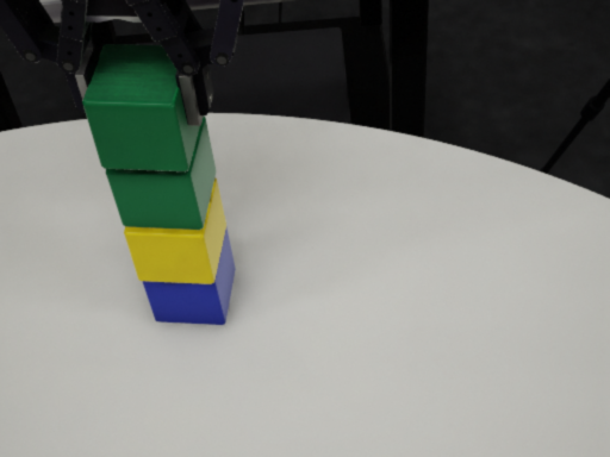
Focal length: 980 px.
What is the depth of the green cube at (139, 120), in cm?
53.3
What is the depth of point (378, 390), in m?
0.625
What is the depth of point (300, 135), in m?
0.777
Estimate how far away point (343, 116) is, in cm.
155.1
